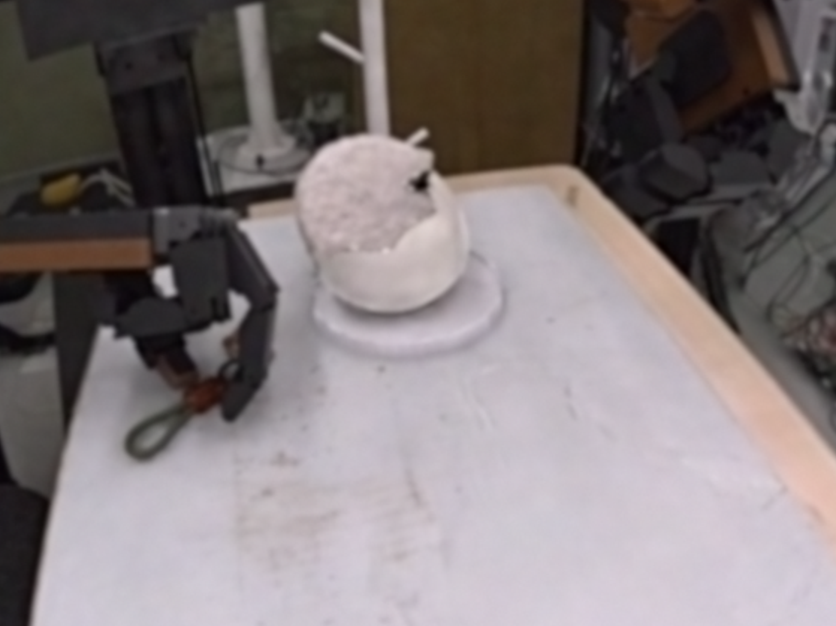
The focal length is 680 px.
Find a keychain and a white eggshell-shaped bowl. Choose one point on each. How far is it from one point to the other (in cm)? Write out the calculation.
Keychain: pixel (201, 396), depth ~ 49.8 cm
White eggshell-shaped bowl: pixel (416, 265), depth ~ 51.1 cm
Difference in the image plane ~ 19.5 cm
Depth difference = 51.1 - 49.8 = 1.3 cm
Total distance = sqrt(difference in the image plane**2 + depth difference**2) = sqrt(19.5**2 + 1.3**2) = 19.5 cm
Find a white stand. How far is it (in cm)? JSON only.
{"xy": [395, 336], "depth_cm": 54.7}
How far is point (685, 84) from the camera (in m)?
0.43
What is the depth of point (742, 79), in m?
0.39
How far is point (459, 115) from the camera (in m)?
2.15
